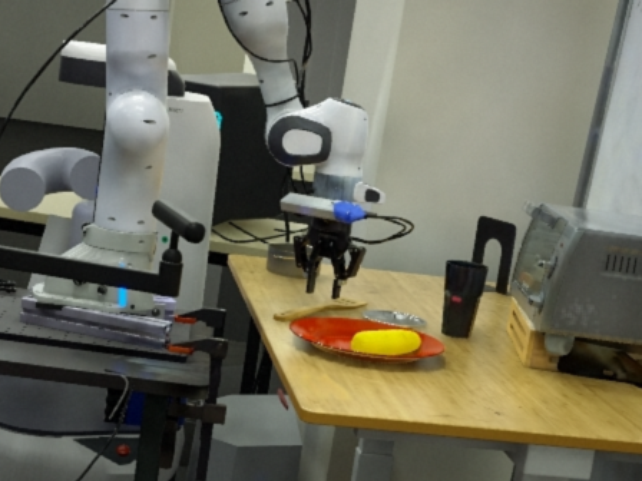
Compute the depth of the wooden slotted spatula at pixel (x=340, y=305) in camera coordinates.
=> The photo places the wooden slotted spatula at pixel (x=340, y=305) at a depth of 9 ft.
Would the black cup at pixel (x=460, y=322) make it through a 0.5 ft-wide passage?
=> Yes.
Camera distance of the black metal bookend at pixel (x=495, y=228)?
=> The black metal bookend at pixel (x=495, y=228) lies at roughly 10 ft from the camera.
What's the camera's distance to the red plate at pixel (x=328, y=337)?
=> From the viewpoint of this photo, the red plate at pixel (x=328, y=337) is 8 ft away.
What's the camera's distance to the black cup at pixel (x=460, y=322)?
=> The range from the camera to the black cup at pixel (x=460, y=322) is 8 ft.
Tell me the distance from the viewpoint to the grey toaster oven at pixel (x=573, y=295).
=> Along the camera's viewing axis, the grey toaster oven at pixel (x=573, y=295) is 7 ft out.
